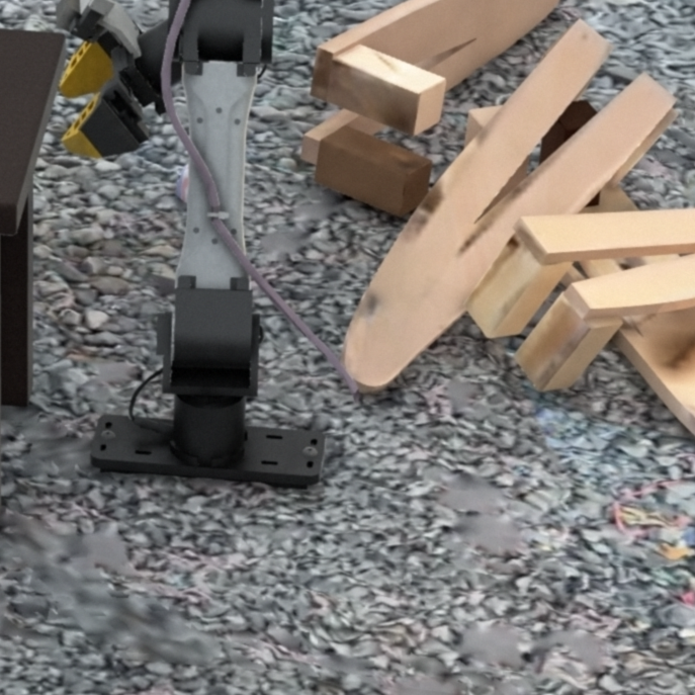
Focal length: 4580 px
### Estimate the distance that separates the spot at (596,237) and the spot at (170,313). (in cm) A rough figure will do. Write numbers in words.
forty-three centimetres

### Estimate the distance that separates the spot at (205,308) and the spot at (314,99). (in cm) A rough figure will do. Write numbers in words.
sixty-six centimetres

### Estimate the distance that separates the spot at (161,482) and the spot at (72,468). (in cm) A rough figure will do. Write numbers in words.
eight centimetres

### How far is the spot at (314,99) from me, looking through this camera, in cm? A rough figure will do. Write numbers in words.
four hundred fifty-two centimetres

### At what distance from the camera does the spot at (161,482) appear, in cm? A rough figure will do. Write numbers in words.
three hundred ninety-five centimetres

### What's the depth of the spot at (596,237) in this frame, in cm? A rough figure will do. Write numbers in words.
four hundred twelve centimetres

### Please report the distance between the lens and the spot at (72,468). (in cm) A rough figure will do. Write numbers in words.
three hundred ninety-six centimetres

